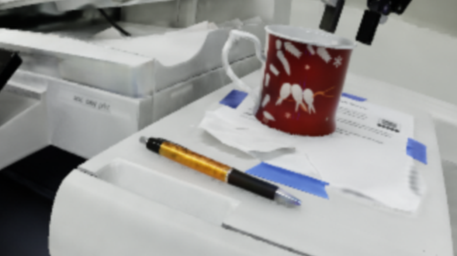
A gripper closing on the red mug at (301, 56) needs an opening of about 4.7 in.
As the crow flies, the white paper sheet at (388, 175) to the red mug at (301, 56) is 5.2 in.
